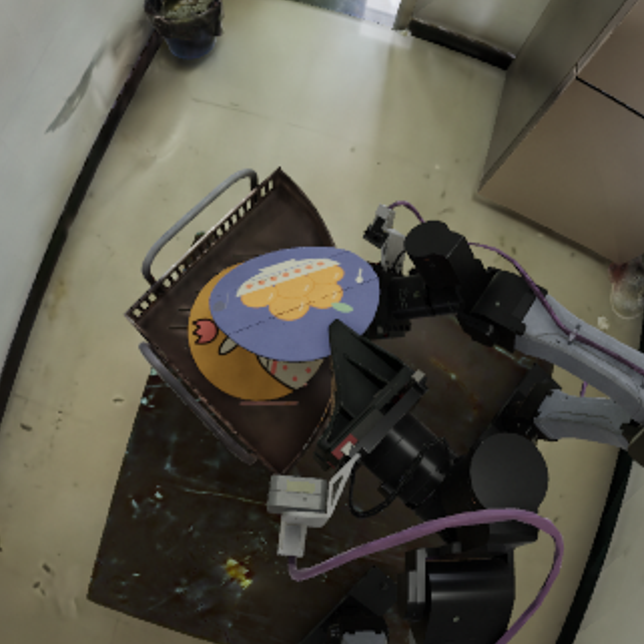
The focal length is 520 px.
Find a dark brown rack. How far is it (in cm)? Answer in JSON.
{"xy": [255, 424], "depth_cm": 56.4}
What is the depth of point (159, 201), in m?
1.678
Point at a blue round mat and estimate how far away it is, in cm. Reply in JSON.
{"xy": [293, 322], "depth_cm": 45.3}
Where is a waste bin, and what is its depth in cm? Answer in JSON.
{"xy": [187, 27], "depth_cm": 153.0}
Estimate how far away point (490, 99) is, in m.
1.740
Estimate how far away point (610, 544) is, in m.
1.417
